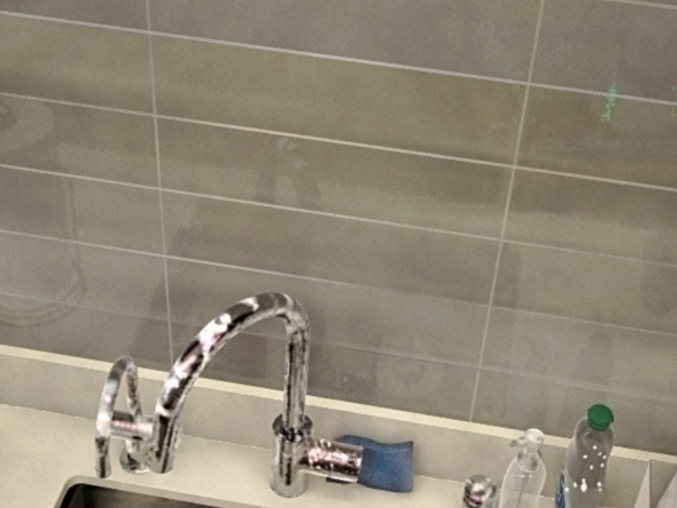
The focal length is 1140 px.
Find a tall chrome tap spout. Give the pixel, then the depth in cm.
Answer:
(295, 344), 135.3 cm

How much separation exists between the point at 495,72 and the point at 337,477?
591mm

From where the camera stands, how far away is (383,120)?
48.14 inches

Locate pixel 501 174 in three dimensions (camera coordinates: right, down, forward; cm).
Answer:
(17.7, -8.6, 123.9)

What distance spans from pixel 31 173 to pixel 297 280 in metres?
0.340

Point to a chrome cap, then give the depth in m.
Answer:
(479,504), 1.467 m

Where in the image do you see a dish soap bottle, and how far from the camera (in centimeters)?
(582,477), 137.4 centimeters

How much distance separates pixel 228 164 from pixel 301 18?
213 mm

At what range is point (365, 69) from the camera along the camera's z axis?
1188 millimetres

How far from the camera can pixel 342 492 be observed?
5.010 ft

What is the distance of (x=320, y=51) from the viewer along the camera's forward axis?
1.184 meters

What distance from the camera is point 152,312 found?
4.831 ft

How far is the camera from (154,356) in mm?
1525

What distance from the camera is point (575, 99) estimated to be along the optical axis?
3.820ft

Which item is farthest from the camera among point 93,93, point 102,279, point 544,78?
point 102,279

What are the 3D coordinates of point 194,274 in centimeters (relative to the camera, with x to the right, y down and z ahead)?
(-17.7, 2.5, 141.7)

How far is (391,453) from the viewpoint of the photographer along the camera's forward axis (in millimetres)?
1506

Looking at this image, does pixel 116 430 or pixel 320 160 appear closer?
pixel 320 160

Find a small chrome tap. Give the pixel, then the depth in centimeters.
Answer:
[137,441], 150.5 centimeters

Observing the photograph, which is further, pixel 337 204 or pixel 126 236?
pixel 126 236

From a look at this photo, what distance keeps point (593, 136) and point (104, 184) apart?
1.862 ft
